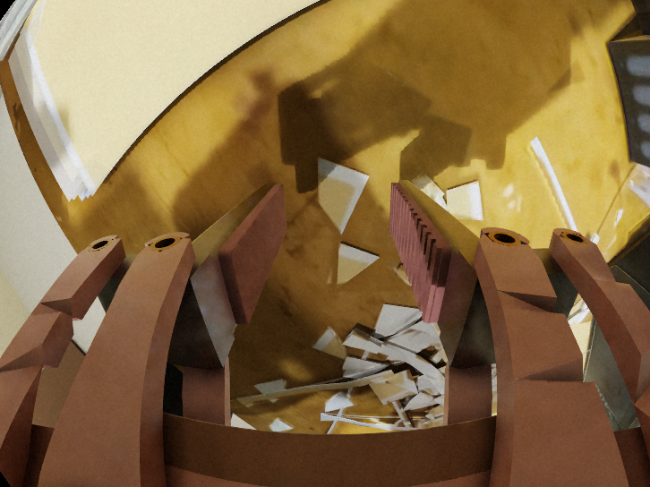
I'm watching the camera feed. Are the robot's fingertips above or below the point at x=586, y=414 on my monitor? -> above
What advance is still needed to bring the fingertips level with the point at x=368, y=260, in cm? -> about 2.5 cm
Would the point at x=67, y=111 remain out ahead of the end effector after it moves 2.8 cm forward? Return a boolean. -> false
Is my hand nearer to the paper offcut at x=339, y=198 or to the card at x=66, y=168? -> the paper offcut
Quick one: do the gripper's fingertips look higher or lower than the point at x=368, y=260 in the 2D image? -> higher
